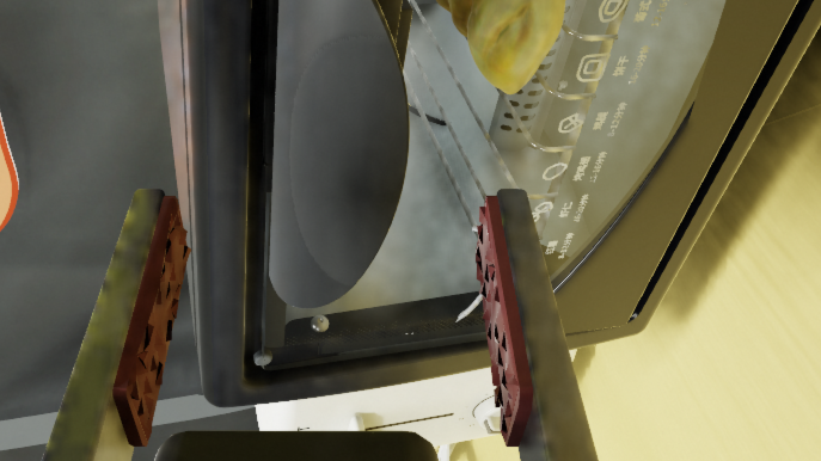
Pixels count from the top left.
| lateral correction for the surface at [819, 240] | Right. |
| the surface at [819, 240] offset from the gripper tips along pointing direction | 6.8 cm. |
